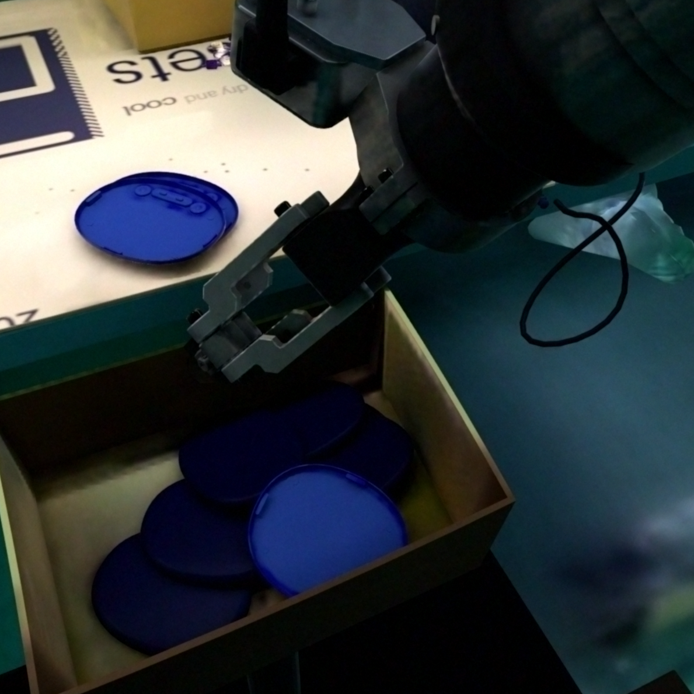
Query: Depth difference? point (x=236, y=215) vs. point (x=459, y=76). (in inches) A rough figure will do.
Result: 10 inches.
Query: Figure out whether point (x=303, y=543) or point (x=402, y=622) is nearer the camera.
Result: Point (x=303, y=543).
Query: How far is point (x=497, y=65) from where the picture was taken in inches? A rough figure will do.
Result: 7 inches.
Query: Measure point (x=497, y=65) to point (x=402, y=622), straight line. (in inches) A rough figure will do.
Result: 38 inches.
